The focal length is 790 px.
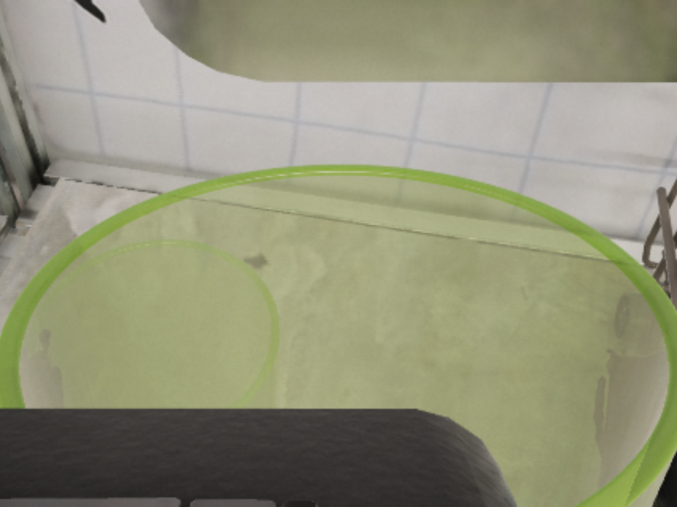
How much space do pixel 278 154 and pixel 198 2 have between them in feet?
1.613

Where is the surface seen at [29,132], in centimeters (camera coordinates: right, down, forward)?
(-20.4, -8.0, 51.8)

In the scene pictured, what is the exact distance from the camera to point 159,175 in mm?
527

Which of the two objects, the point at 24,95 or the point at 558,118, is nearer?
the point at 558,118

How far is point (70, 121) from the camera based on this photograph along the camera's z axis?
52.3 centimetres

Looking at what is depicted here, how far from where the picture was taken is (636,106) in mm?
446

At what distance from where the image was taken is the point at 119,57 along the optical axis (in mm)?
478

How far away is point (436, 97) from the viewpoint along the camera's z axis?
18.23 inches

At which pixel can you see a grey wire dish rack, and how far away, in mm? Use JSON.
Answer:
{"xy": [673, 281], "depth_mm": 352}

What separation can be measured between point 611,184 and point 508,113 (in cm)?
8.3

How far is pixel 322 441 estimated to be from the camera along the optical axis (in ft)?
0.126

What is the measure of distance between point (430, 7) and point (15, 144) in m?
0.521

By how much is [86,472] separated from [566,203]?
1.637 ft

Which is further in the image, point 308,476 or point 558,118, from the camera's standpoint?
point 558,118

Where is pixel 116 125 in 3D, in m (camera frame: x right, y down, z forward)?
(-0.147, -0.084, 0.520)

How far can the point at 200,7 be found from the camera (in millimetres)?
29

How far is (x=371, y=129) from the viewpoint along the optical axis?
19.21 inches

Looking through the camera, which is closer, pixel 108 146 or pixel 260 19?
pixel 260 19
